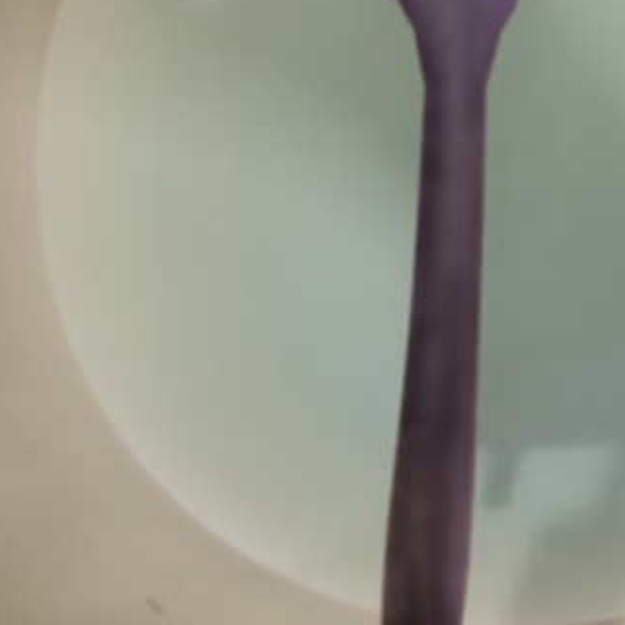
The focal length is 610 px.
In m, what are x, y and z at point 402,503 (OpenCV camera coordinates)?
(0.012, 0.028, 0.085)

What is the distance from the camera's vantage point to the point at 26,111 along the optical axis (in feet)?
0.346

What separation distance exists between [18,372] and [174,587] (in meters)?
0.083

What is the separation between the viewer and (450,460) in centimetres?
8.0

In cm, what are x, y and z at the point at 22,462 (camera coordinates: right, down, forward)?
(-7.3, 3.9, 14.2)

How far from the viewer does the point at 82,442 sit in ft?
0.497

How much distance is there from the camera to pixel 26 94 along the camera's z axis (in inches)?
4.06

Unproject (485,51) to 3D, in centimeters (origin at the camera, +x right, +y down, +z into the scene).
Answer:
(1.8, -2.8, 6.0)

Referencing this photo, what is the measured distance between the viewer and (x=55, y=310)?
5.28 inches

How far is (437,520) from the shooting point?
8.4cm

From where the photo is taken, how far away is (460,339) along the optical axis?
7.2cm

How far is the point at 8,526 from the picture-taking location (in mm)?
141

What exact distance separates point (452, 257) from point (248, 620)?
0.162 m

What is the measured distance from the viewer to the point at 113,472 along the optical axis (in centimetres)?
15.9
